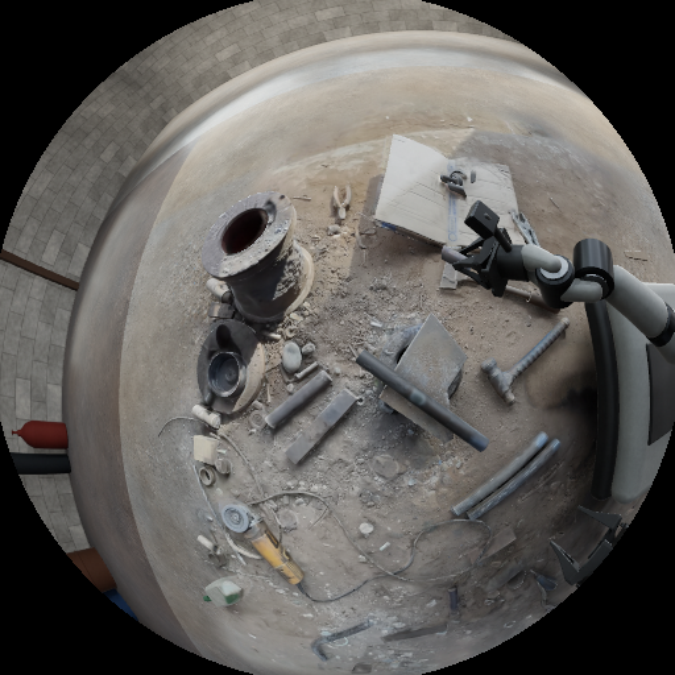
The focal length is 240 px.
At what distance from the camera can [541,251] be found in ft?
0.707

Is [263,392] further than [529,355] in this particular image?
Yes

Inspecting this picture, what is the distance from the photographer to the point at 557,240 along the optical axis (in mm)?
449

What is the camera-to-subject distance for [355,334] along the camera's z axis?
560 millimetres

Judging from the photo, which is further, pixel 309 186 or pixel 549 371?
pixel 309 186

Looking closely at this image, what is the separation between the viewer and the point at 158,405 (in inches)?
27.78

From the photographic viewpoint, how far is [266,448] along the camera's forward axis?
1.806 feet

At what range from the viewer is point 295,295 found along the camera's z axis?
59.0 centimetres

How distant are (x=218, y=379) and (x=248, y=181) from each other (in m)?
0.821

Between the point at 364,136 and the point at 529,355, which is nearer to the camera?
the point at 529,355

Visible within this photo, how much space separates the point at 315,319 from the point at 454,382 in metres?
0.353

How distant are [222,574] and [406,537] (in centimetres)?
70.7

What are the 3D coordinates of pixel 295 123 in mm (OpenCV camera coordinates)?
(-217, -1120, 884)

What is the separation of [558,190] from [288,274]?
0.954 metres

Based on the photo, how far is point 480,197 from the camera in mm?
529

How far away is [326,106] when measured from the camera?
2.855 ft

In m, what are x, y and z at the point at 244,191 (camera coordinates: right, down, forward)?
(-0.385, -0.603, 0.813)
